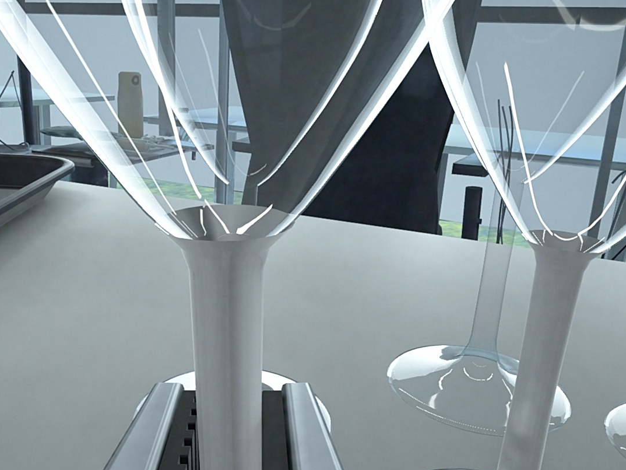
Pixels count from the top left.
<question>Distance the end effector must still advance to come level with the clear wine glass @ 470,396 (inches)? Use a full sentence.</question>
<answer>The forward distance from the fingertips along the gripper's axis to the clear wine glass @ 470,396 is 4.8 in.</answer>
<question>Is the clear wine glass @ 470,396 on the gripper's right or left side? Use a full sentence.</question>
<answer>The clear wine glass @ 470,396 is positioned to the gripper's right.</answer>
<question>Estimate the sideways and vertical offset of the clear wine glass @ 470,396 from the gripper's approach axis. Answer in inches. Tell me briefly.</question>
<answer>Go 3.1 in to the right and 1.8 in down.</answer>
